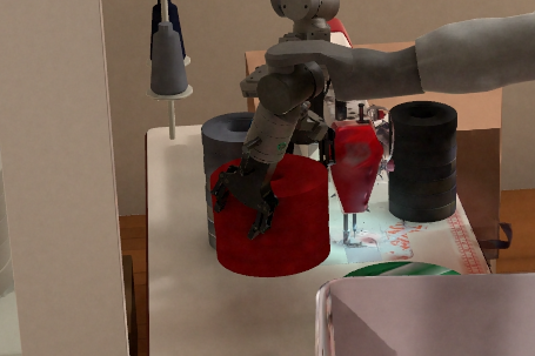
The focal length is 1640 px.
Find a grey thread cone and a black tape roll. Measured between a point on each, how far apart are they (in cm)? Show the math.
Grey thread cone: at (172, 67), depth ≈ 292.5 cm
Black tape roll: at (420, 142), depth ≈ 267.1 cm
Gap in the image plane ≈ 44.7 cm
Depth gap = 292.5 - 267.1 = 25.4 cm
Straight-line distance = √(gap in the image plane² + depth gap²) = √(44.7² + 25.4²) = 51.4 cm
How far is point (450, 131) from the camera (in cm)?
268.5
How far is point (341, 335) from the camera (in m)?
2.126
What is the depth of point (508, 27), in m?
2.097
